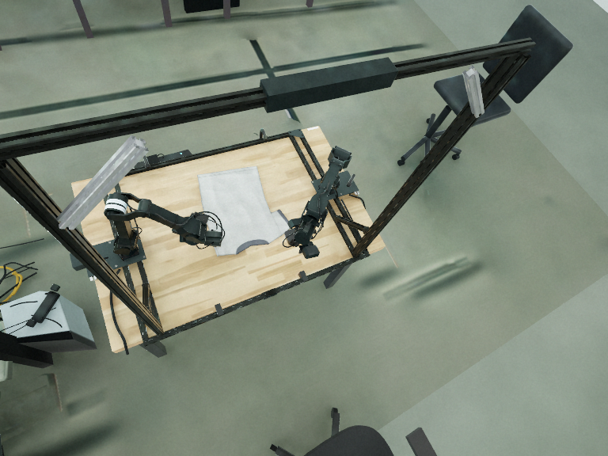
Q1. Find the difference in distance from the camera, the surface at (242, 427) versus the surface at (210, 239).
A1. About 1.9 ft

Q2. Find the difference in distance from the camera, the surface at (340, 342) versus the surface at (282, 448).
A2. About 1.2 ft

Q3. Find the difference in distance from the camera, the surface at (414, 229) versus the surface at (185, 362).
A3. About 2.3 ft

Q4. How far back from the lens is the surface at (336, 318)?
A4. About 7.4 ft

